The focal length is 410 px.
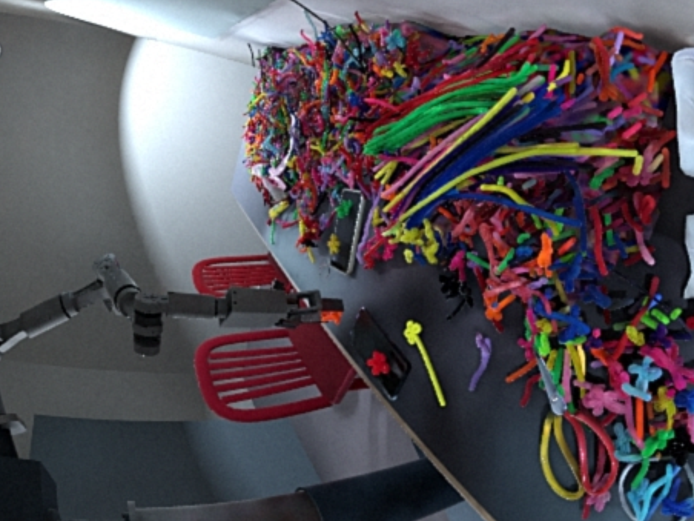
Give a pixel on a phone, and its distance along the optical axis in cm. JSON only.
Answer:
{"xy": [352, 225], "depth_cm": 77.9}

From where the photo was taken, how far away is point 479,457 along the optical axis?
0.481 m

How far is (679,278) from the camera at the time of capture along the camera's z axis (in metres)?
0.289

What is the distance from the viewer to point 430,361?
1.903ft

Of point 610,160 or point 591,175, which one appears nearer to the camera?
point 610,160

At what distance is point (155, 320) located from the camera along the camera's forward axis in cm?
57.8

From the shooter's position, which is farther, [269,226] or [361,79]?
[269,226]

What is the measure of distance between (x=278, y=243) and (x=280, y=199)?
12.7 centimetres

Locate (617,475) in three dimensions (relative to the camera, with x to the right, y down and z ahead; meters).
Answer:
(0.271, 0.233, 0.316)

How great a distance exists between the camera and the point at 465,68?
48.0cm

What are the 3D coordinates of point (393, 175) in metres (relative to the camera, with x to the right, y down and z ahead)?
(0.067, -0.122, 0.576)

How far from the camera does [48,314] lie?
0.709 metres

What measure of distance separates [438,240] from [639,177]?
0.286 metres

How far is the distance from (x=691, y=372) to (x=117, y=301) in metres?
0.786

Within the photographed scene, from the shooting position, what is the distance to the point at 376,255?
2.256ft

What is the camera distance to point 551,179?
41.4cm

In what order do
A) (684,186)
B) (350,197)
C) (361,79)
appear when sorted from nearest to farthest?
(684,186) → (361,79) → (350,197)

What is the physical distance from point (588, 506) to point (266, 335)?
1551 mm
